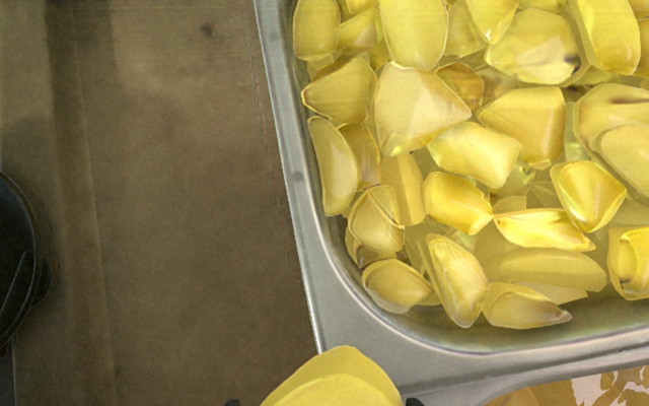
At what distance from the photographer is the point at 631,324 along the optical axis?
152 millimetres

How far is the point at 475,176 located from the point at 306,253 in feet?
0.307

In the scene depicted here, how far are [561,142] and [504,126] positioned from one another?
0.103 ft

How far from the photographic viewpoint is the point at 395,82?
0.590ft

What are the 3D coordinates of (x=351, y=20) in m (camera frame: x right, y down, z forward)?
(0.015, -0.104, 0.201)

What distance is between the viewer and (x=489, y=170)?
0.175 meters

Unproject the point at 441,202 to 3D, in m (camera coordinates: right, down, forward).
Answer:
(0.062, 0.000, 0.185)

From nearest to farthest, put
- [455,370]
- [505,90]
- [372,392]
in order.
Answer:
[372,392] < [455,370] < [505,90]

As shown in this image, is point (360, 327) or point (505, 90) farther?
point (505, 90)

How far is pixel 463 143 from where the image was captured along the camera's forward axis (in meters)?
0.178

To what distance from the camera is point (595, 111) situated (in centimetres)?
18.4

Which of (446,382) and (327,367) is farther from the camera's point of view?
(446,382)

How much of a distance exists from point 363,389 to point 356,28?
180mm

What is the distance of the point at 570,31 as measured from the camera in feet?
0.638

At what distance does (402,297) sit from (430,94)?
0.101m

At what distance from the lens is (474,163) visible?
0.177 metres

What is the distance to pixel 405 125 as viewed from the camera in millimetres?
173

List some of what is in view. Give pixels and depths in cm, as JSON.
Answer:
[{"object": "potato wedge", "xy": [490, 166], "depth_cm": 17.5}]
